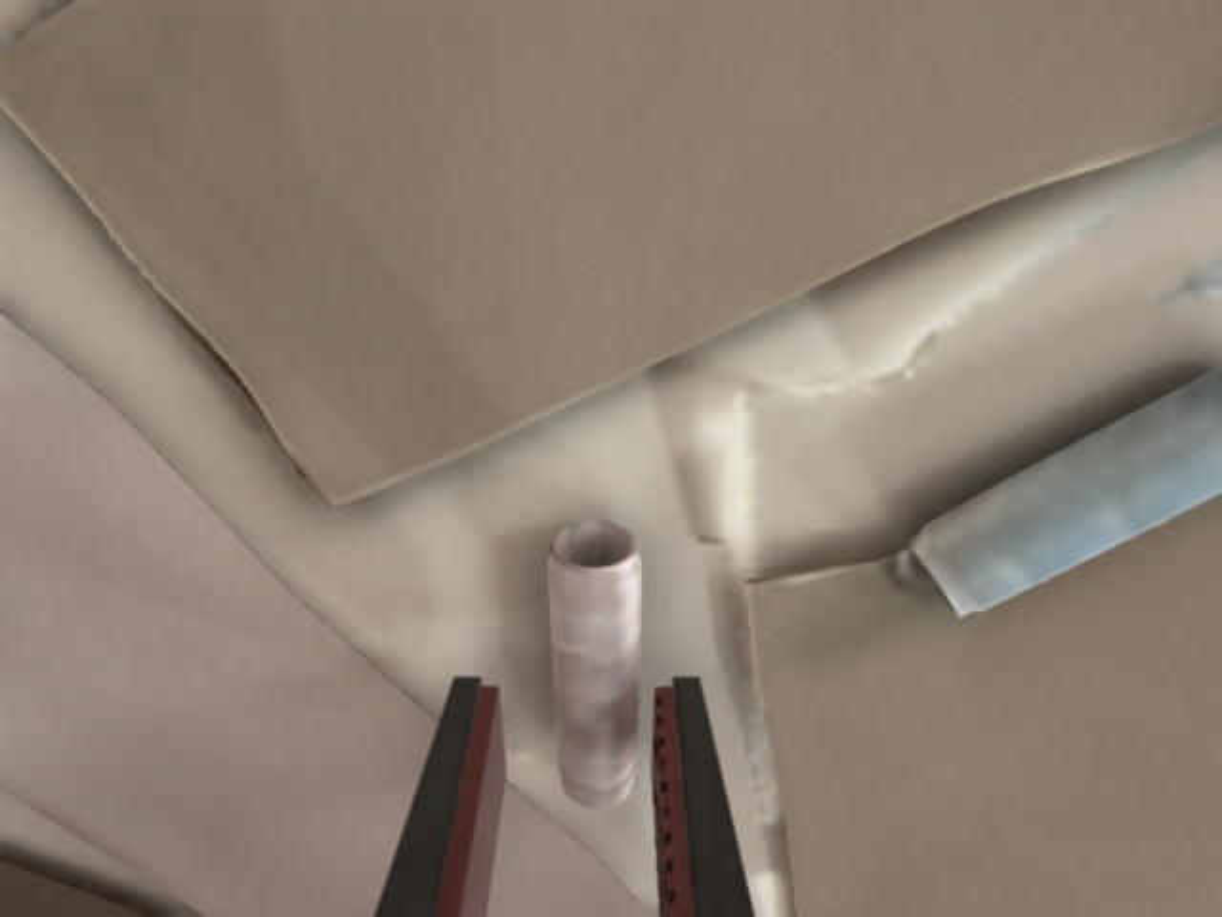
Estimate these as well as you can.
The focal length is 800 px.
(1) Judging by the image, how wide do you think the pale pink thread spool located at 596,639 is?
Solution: 1.5 cm
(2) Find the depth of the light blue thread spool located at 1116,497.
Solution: 11.3 cm
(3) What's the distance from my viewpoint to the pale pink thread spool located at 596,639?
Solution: 12.7 cm
